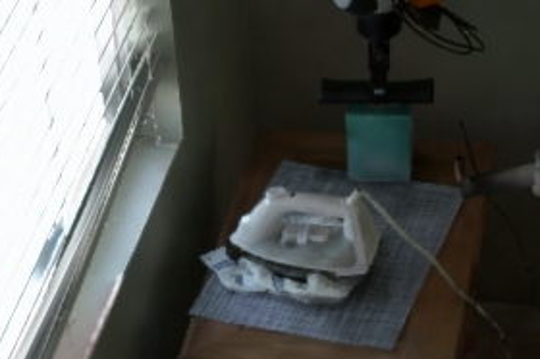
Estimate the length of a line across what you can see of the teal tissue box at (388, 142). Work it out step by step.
Actual size ≈ 10.9 cm
Endpoints: (347, 142), (412, 142)
Apparent size = 412 − 347 = 65 px
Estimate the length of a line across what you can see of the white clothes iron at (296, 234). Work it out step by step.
Actual size ≈ 24.0 cm
Endpoints: (229, 236), (379, 233)
Apparent size = √((379 − 229)² + (236 − 233)²) = 150 px
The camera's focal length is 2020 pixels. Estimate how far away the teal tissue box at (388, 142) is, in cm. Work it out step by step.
Distance = focal length × actual size / apparent size = 2020 × 10.9 / 65 = 338.7 cm
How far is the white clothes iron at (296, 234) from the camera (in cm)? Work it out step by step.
Distance = focal length × actual size / apparent size = 2020 × 24.0 / 150 = 323.2 cm
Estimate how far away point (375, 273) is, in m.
3.220
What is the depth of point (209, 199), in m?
3.545
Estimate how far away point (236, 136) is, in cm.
372.2
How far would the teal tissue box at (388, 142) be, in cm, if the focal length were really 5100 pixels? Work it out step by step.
Distance = focal length × actual size / apparent size = 5100 × 10.9 / 65 = 855.2 cm
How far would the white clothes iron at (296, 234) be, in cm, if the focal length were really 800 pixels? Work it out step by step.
Distance = focal length × actual size / apparent size = 800 × 24.0 / 150 = 128.0 cm
